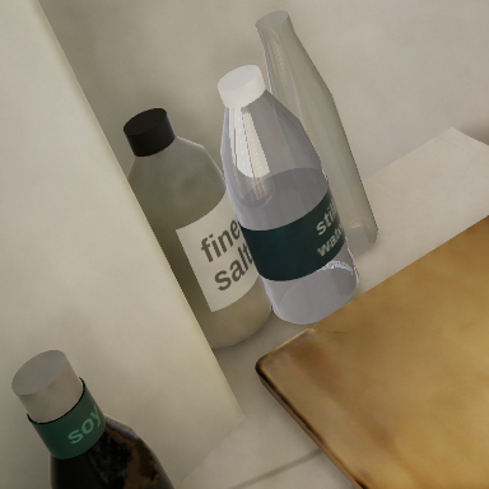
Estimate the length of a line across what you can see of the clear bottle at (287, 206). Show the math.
True span ~ 8.0 cm
Endpoints: (239, 224), (332, 190)
Span in pixels = sqrt((332 - 239)**2 + (224 - 190)**2) = 99 px
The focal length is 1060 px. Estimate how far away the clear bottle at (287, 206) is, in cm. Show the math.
Distance from the camera = focal length * true span / span in pixels = 1060 * 8.0 / 99 = 85.7 cm
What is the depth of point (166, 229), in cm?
84.7
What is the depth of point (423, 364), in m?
0.778
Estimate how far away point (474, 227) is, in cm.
88.0
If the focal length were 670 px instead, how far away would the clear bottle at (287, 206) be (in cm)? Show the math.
Distance from the camera = focal length * true span / span in pixels = 670 * 8.0 / 99 = 54.1 cm
